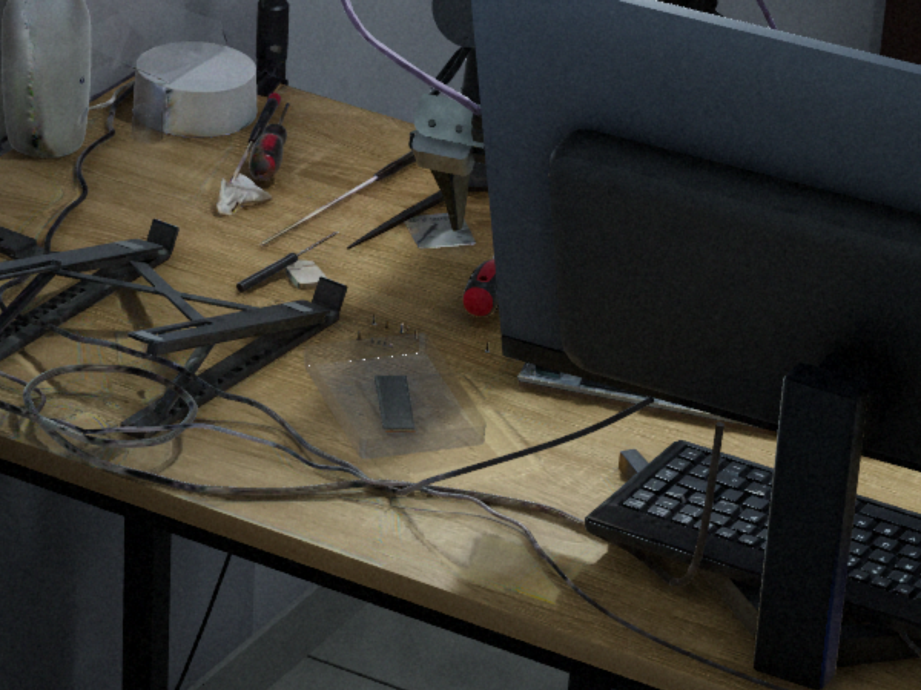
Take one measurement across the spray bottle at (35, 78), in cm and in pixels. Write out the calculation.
True size ≈ 6.8 cm
Endpoints: (1, 78), (90, 78)
Size in pixels = 90 − 1 = 89 px
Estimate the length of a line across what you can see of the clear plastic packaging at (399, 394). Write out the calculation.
True size ≈ 9.8 cm
Endpoints: (327, 403), (463, 387)
Size in pixels = √((463 − 327)² + (403 − 387)²) = 137 px
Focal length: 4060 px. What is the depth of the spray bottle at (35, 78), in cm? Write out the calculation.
Depth = focal length × true size / size in pixels = 4060 × 6.8 / 89 = 310.2 cm
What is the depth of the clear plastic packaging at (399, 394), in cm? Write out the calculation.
Depth = focal length × true size / size in pixels = 4060 × 9.8 / 137 = 290.4 cm
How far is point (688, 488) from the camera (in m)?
2.746
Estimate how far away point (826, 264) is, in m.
2.521
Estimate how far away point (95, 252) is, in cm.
296.3
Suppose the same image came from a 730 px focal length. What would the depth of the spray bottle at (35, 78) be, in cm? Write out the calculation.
Depth = focal length × true size / size in pixels = 730 × 6.8 / 89 = 55.8 cm
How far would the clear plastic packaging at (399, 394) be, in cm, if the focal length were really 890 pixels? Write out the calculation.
Depth = focal length × true size / size in pixels = 890 × 9.8 / 137 = 63.7 cm
